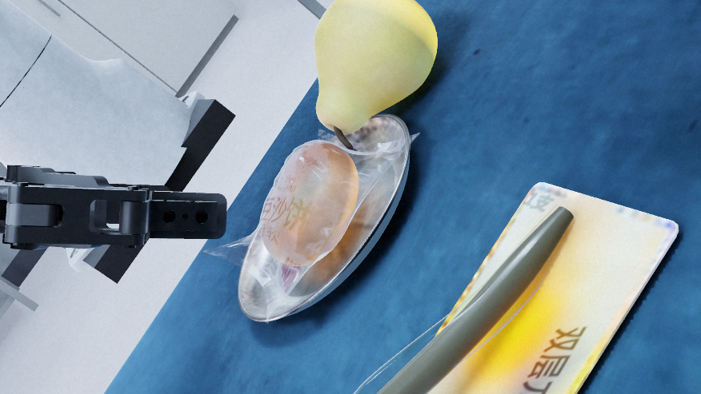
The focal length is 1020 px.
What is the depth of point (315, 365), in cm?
49.6
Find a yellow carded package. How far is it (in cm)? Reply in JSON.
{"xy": [574, 276], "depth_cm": 38.3}
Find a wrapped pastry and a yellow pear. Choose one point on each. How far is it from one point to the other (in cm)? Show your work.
Wrapped pastry: pixel (332, 196), depth ≈ 53.2 cm
Yellow pear: pixel (378, 21), depth ≈ 57.0 cm
Offset in the image plane ≈ 9.8 cm
Depth offset = 57.0 - 53.2 = 3.8 cm
Total distance = √(offset in the image plane² + depth offset²) = √(9.8² + 3.8²) = 10.5 cm
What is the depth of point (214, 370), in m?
0.581
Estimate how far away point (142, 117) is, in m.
0.849
